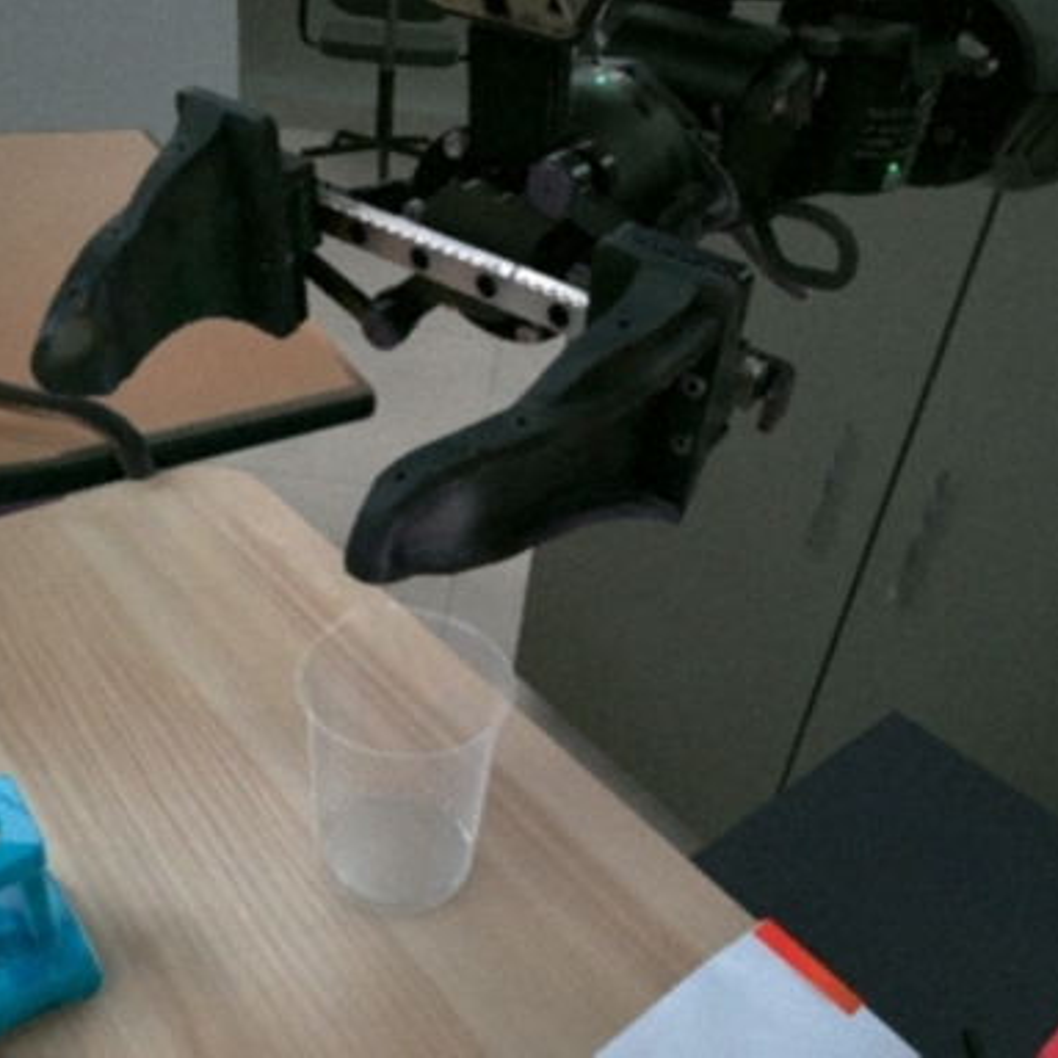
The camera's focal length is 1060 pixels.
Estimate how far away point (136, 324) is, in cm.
24.5
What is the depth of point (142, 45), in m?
1.877
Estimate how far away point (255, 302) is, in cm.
28.3
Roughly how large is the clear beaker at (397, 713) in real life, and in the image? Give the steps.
Real size ≈ 10.9 cm
Opposite edges: (349, 900), (424, 610)
Size in pixels = √((424 - 349)² + (900 - 610)²) = 300 px
